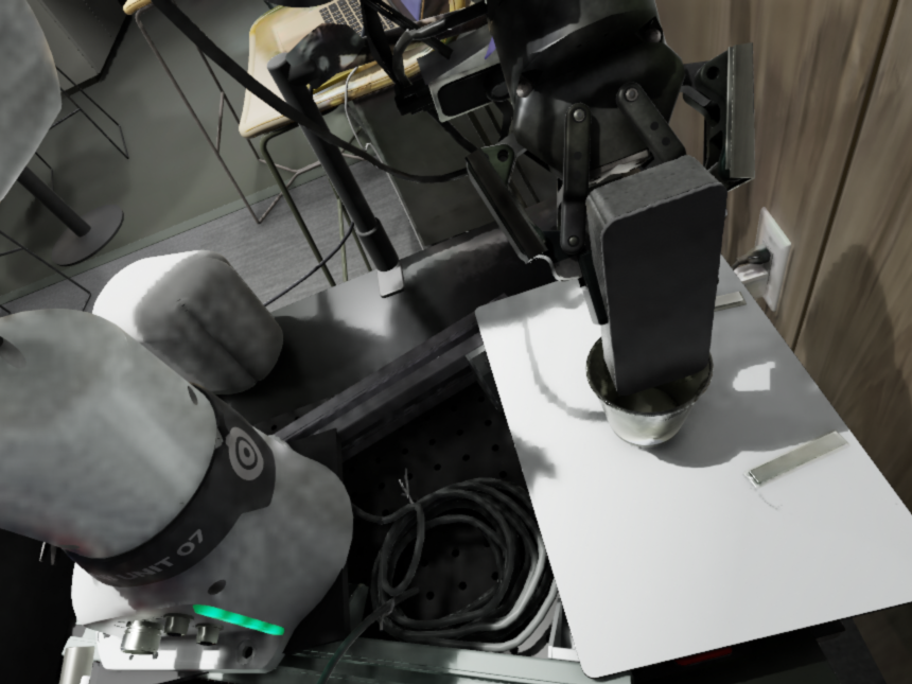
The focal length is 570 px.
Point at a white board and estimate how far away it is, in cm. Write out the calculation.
Position in the image: (715, 530)
Endpoints: (532, 504), (836, 412)
Apparent size = √((836 - 532)² + (504 - 412)²) = 318 px
Physical size ≈ 20.0 cm
Distance = focal length × physical size / apparent size = 570 × 20.0 / 318 = 35.8 cm
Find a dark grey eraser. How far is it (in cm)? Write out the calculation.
Position in the image: (669, 280)
Endpoints: (598, 282), (718, 267)
Apparent size = √((718 - 598)² + (282 - 267)²) = 121 px
Physical size ≈ 5.6 cm
Distance = focal length × physical size / apparent size = 570 × 5.6 / 121 = 26.4 cm
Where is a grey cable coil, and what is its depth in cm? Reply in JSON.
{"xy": [405, 524], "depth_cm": 43.4}
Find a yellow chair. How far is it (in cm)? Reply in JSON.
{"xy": [264, 115], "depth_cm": 93.5}
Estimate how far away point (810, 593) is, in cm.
31.3
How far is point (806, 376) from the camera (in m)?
0.381
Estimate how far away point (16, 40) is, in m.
0.196
